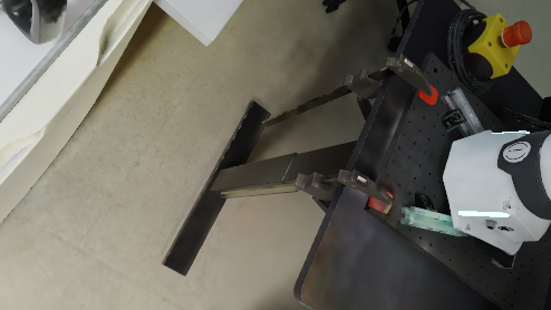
sensor-to-spot at 300,160 distance (feet): 3
closer one (the yellow emergency stop box at 489,56, the spot at 71,61): spot at 71,61
the spot at 300,160 ↔ the spot at 210,136 distance (feet): 2
depth reading for the spot at 210,136 (feet): 5
greater camera distance (the spot at 255,131, the spot at 390,99): spot at 255,131
estimated 3D distance, the yellow emergency stop box at 489,56 to the spot at 183,137 (feet): 3
the spot at 278,253 distance from viewpoint (feet): 5
the spot at 183,137 z distance from camera (feet): 5
